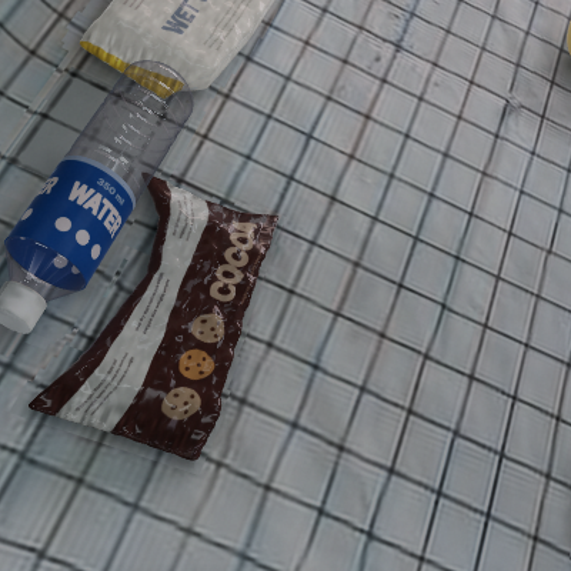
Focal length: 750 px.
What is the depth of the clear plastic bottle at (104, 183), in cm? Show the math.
True span ≈ 5.8 cm
Edge pixels: (64, 156), (135, 204)
Span in pixels = sqrt((135 - 64)^2 + (204 - 156)^2) = 86 px
Depth = focal length * true span / span in pixels = 750 * 5.8 / 86 = 50.6 cm
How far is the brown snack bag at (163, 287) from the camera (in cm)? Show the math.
True span ≈ 18.7 cm
Edge pixels: (116, 435), (193, 195)
Span in pixels = sqrt((193 - 116)^2 + (435 - 195)^2) = 252 px
Depth = focal length * true span / span in pixels = 750 * 18.7 / 252 = 55.7 cm
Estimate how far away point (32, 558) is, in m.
0.457
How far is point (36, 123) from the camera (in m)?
0.584
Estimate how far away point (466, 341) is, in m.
0.591
